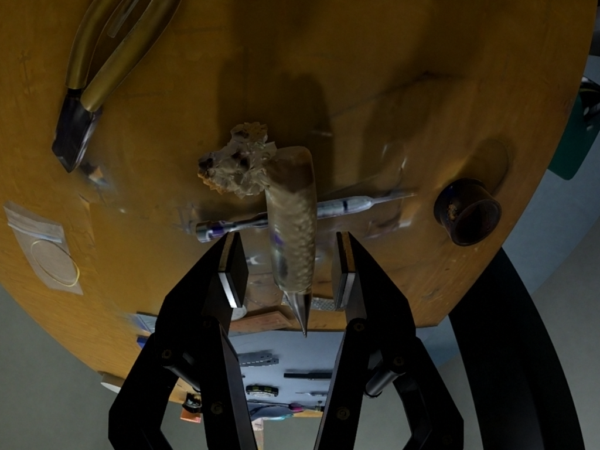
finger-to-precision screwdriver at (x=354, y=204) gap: 3.8 centimetres
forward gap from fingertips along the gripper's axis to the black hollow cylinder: 1.4 centimetres
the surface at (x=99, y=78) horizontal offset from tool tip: 7.3 centimetres to the left
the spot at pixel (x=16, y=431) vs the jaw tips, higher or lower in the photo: Lower
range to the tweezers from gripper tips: 18.7 centimetres
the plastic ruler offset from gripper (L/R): 1.9 centimetres to the left
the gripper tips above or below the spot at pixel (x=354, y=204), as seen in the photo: Below
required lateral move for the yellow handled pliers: Left
